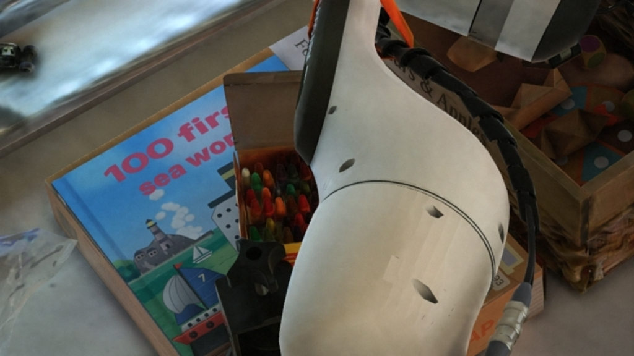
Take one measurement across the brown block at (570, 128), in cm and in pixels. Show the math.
True span ≈ 2.8 cm
Edge pixels: (563, 115), (580, 147)
Span in pixels = √((580 - 563)² + (147 - 115)²) = 36 px
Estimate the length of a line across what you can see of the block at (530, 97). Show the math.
True span ≈ 2.8 cm
Edge pixels: (521, 84), (542, 114)
Span in pixels = √((542 - 521)² + (114 - 84)²) = 37 px
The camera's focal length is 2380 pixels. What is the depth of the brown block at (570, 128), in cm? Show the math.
Depth = focal length × true span / span in pixels = 2380 × 2.8 / 36 = 185.1 cm
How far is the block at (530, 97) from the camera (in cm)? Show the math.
Depth = focal length × true span / span in pixels = 2380 × 2.8 / 37 = 180.1 cm
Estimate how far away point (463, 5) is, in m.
1.513
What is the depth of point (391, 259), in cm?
129.6
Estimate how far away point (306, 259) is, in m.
1.324
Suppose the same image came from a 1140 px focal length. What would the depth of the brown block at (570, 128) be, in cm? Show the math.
Depth = focal length × true span / span in pixels = 1140 × 2.8 / 36 = 88.7 cm
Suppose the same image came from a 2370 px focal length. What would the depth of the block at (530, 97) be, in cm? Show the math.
Depth = focal length × true span / span in pixels = 2370 × 2.8 / 37 = 179.4 cm
